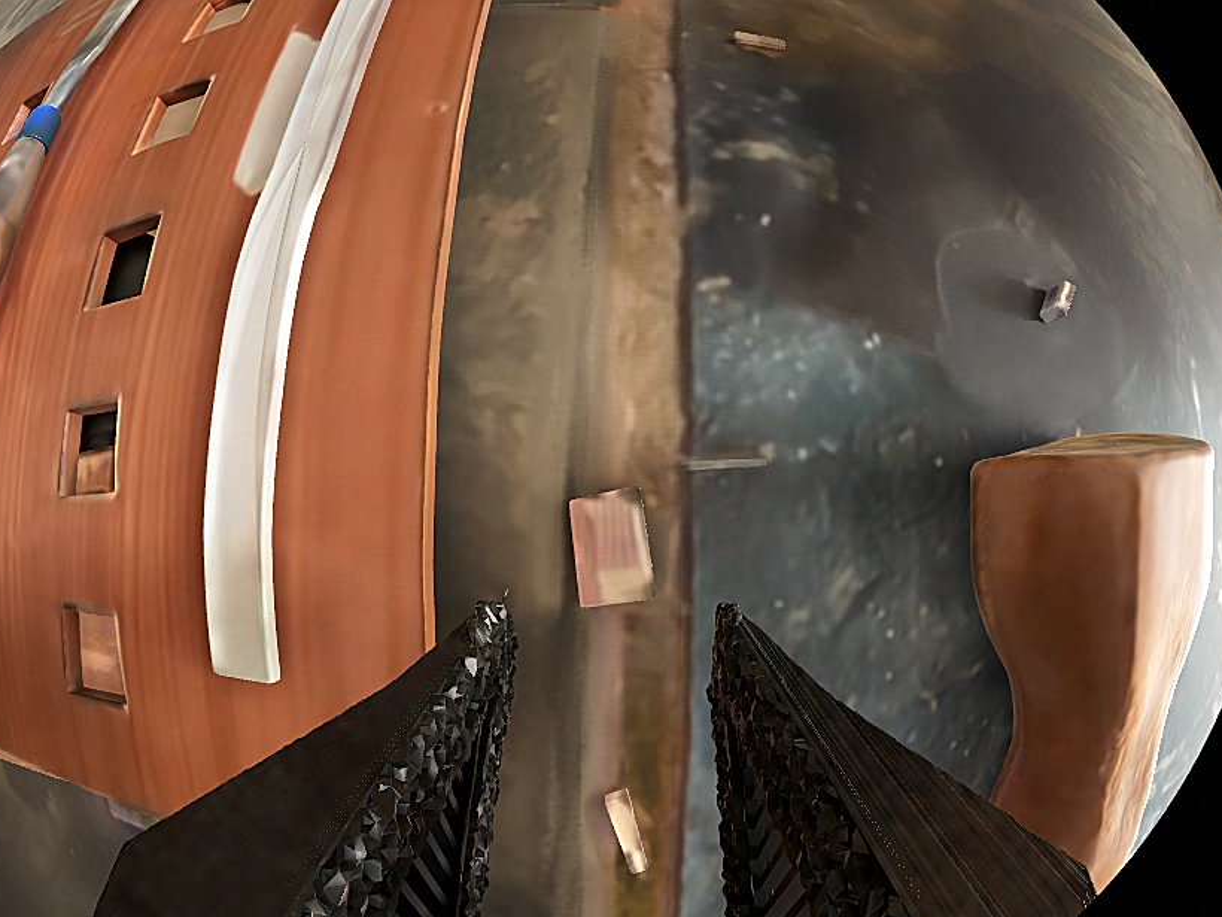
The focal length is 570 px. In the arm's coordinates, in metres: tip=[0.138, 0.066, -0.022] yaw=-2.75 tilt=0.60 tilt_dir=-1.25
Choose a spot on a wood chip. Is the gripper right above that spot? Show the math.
Wood chip: at (626, 832)
Where the gripper would land: (603, 597)
Error right in the image: about 0.010 m
Error up in the image: about -0.076 m
Image right, in the arm's axes = (cos(yaw), sin(yaw)) = (cos(-2.75), sin(-2.75)) = (-0.924, -0.382)
Image up, in the arm's axes = (-sin(yaw), cos(yaw)) = (0.382, -0.924)
Move = error right * image right + error up * image up = 0.010 * (-0.924, -0.382) + (-0.076) * (0.382, -0.924) = (-0.038, 0.066) m
Goal = tip + move = (0.138, 0.066) + (-0.038, 0.066) = (0.100, 0.132) m
Distance to move = sqrt((-0.038)^2 + 0.066^2) = 0.076 m
Lined up (within 0.02 m)? 0.076 >= 0.02, so no
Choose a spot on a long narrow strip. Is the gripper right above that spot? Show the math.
Long narrow strip: at (251, 337)
Where the gripper would land: (603, 597)
Error right in the image: about -0.104 m
Error up in the image: about 0.071 m
Image right, in the arm's axes = (cos(yaw), sin(yaw)) = (cos(-2.75), sin(-2.75)) = (-0.924, -0.382)
Image up, in the arm's axes = (-sin(yaw), cos(yaw)) = (0.382, -0.924)
Move = error right * image right + error up * image up = -0.104 * (-0.924, -0.382) + 0.071 * (0.382, -0.924) = (0.123, -0.026) m
Goal = tip + move = (0.138, 0.066) + (0.123, -0.026) = (0.261, 0.040) m
Distance to move = sqrt(0.123^2 + (-0.026)^2) = 0.126 m
Lined up (within 0.02 m)? 0.126 >= 0.02, so no
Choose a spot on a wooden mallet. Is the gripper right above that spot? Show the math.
Wooden mallet: at (1043, 562)
Where the gripper would land: (603, 597)
Error right in the image: about 0.125 m
Error up in the image: about 0.013 m
Image right, in the arm's axes = (cos(yaw), sin(yaw)) = (cos(-2.75), sin(-2.75)) = (-0.924, -0.382)
Image up, in the arm's axes = (-sin(yaw), cos(yaw)) = (0.382, -0.924)
Move = error right * image right + error up * image up = 0.125 * (-0.924, -0.382) + 0.013 * (0.382, -0.924) = (-0.111, -0.060) m
Goal = tip + move = (0.138, 0.066) + (-0.111, -0.060) = (0.027, 0.006) m
Distance to move = sqrt((-0.111)^2 + (-0.060)^2) = 0.126 m
Lined up (within 0.02 m)? 0.126 >= 0.02, so no
